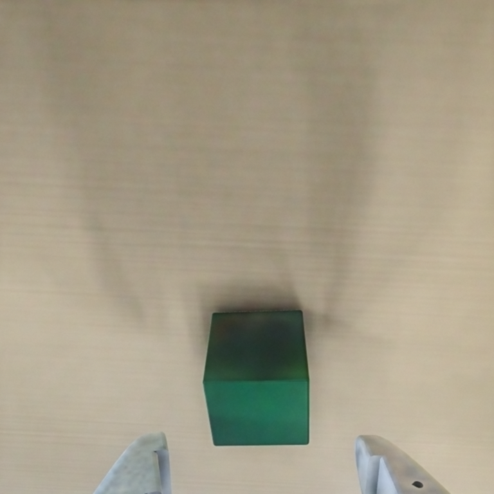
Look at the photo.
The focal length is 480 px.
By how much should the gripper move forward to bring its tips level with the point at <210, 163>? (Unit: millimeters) 13 millimeters.
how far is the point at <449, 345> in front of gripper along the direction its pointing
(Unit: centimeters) 2.3 centimeters.
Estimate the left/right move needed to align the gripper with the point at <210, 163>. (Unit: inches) Left: 0.5 inches.
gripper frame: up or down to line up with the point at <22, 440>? Down.
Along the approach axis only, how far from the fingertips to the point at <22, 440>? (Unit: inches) 1.4 inches.
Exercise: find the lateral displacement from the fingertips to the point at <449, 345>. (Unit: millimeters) Right: 43 millimeters.
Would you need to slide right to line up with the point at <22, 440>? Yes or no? No.
